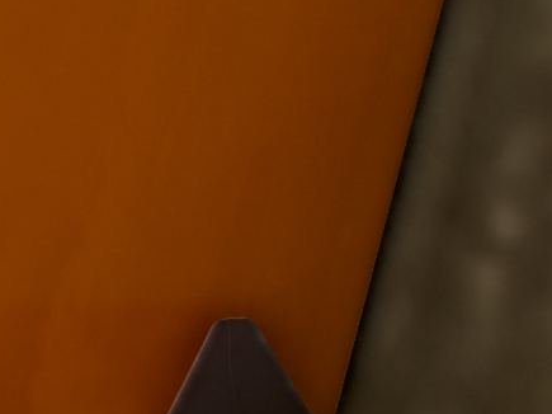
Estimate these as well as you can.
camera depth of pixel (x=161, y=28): 9.8 cm
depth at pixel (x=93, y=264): 9.6 cm
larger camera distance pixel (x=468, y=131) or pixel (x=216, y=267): pixel (x=468, y=131)
